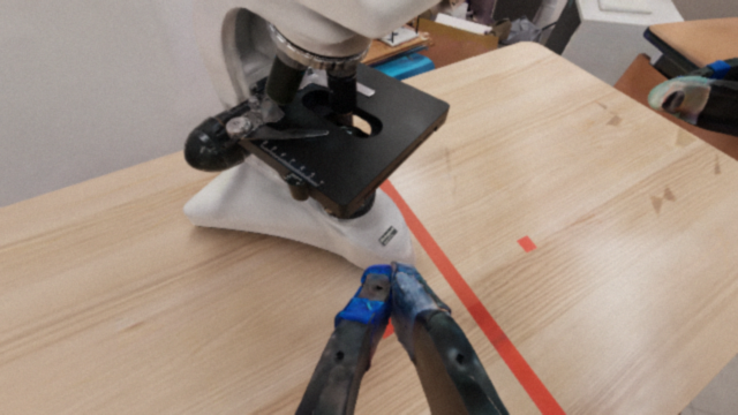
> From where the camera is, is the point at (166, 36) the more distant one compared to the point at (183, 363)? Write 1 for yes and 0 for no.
1
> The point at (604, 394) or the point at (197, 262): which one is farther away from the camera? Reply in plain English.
Between the point at (604, 394) and the point at (197, 262), the object deeper in the scene is the point at (197, 262).
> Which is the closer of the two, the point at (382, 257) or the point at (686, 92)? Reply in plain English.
Measured from the camera, the closer of the point at (382, 257) and the point at (686, 92) is the point at (686, 92).
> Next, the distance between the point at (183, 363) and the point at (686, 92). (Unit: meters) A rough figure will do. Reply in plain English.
The distance separating the point at (183, 363) and the point at (686, 92) is roughly 0.48 m.
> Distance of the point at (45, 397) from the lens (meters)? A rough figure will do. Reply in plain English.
In camera coordinates, the point at (45, 397) has a depth of 0.28 m.
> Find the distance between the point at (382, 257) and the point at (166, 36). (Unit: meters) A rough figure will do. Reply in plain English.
The distance of the point at (382, 257) from the point at (166, 36) is about 1.04 m.
